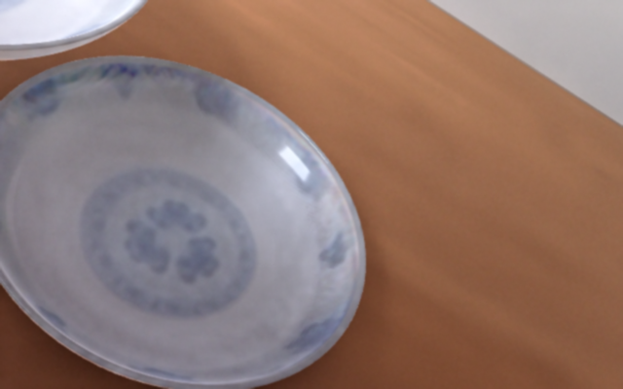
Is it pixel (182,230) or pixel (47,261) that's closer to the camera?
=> pixel (47,261)
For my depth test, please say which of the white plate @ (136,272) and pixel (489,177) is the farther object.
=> pixel (489,177)
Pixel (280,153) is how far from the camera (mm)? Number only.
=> 426
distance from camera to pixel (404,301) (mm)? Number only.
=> 434
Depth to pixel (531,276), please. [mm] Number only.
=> 509
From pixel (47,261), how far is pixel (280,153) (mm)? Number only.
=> 154
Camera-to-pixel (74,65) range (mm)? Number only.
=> 372
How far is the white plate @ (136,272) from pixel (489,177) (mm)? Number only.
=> 318
